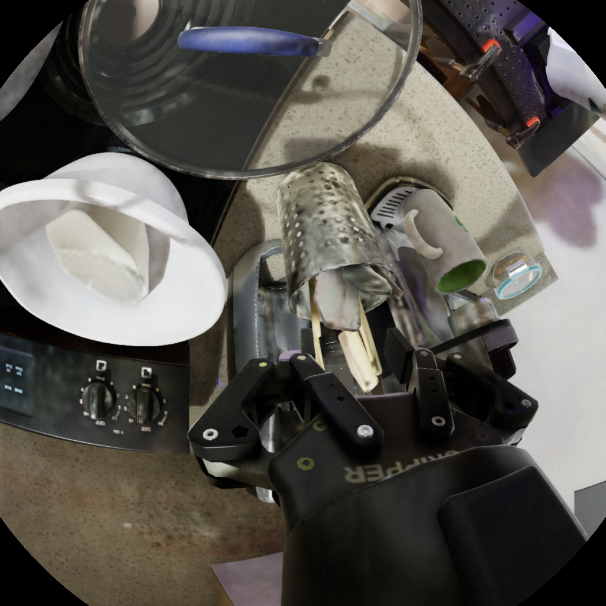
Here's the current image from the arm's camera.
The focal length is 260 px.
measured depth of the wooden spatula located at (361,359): 12.2 inches.
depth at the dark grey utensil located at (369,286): 7.6 inches.
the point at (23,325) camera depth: 8.8 inches.
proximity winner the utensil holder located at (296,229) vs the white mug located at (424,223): The utensil holder.
